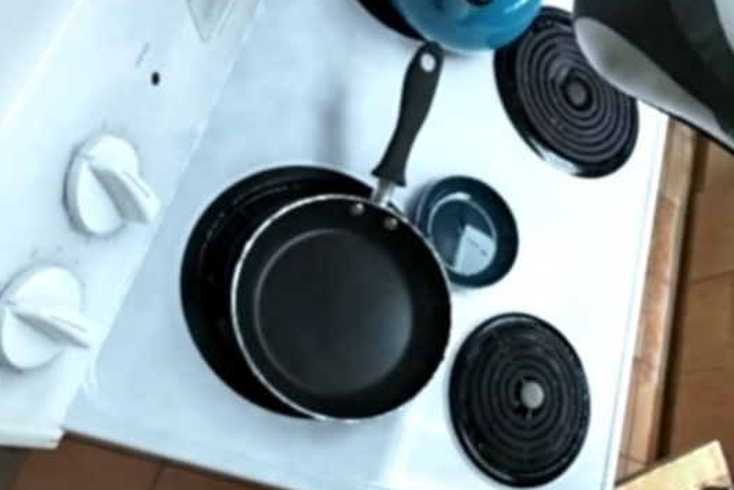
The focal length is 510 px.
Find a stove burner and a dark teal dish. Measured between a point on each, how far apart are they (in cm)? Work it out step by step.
Stove burner: pixel (576, 93), depth ≈ 67.6 cm
Dark teal dish: pixel (454, 218), depth ≈ 57.0 cm
Difference in the image plane ≈ 25.2 cm
Depth difference = 67.6 - 57.0 = 10.6 cm
Straight-line distance = √(difference in the image plane² + depth difference²) = √(25.2² + 10.6²) = 27.3 cm
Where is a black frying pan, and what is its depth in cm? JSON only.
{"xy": [342, 286], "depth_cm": 49.2}
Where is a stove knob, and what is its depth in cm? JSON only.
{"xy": [110, 203], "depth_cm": 26.0}
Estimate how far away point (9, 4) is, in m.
0.208
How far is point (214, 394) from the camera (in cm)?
44.2
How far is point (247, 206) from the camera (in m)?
0.490
